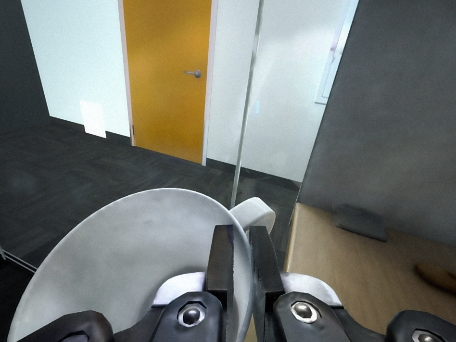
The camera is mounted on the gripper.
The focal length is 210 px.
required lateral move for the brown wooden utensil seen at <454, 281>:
right
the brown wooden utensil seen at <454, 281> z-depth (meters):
0.191
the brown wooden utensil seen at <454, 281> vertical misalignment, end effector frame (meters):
down 0.089
